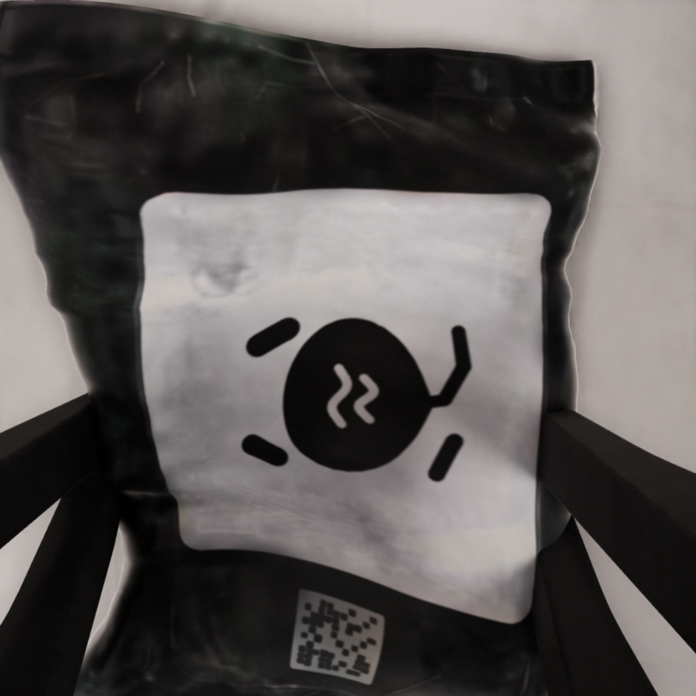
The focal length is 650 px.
**Question:** Which of the point at (x=598, y=210) and the point at (x=201, y=163) is at the greater distance from the camera?
**Answer:** The point at (x=598, y=210).

**Question:** Which is farther away in this picture, the point at (x=669, y=124) or the point at (x=93, y=297)?
**Answer:** The point at (x=669, y=124).

**Question:** If I'm looking through this camera, how far away is the point at (x=456, y=514) (inches)?
**Answer:** Approx. 3.6 in.

**Question:** I'd like the distance from the camera to the point at (x=342, y=474). Use inches.
**Answer:** Approx. 3.6 in.

**Question:** Please determine how far apart the point at (x=201, y=163) and the point at (x=93, y=297) are. Use inches.
**Answer:** Approx. 0.9 in.

**Question:** what depth is the point at (x=279, y=571) at
Use inches.
**Answer:** Approx. 4.0 in.

